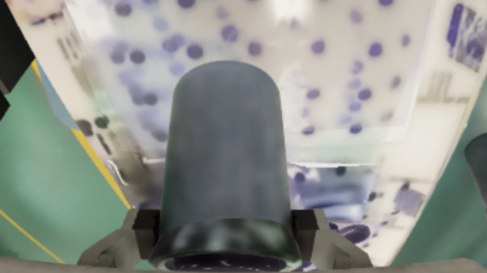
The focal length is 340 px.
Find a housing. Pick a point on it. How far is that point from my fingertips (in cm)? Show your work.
Where the fingertips would meet: pixel (226, 219), depth ≈ 15.7 cm
Housing: pixel (229, 103), depth ≈ 14.8 cm
Forward = object depth - fingertip depth = 14.8 - 15.7 = -0.9 cm
Right of the fingertips ≈ 0.2 cm
Down from the fingertips ≈ -5.2 cm
Total distance = √(forward² + right² + down²) = √((-0.9)² + 0.2² + (-5.2)²) = 5.3 cm
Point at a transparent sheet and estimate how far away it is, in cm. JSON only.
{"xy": [393, 134], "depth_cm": 33.2}
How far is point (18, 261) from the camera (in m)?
0.103
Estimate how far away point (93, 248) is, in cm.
12.2
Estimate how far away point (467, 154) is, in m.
0.366
